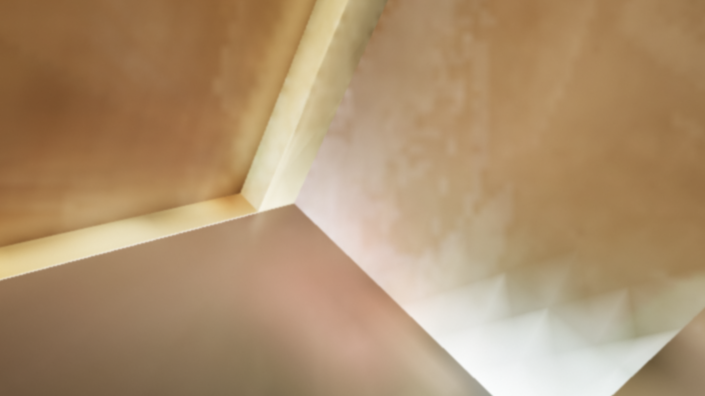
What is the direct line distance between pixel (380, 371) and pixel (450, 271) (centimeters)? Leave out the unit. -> 6.5
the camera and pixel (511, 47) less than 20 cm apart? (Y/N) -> N
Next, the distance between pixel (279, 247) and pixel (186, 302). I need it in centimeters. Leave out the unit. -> 7.6
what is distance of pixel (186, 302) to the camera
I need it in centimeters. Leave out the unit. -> 27.2
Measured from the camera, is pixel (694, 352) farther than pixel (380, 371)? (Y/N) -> Y
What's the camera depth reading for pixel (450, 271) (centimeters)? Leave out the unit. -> 31.5
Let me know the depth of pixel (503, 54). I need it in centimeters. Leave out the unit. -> 27.7
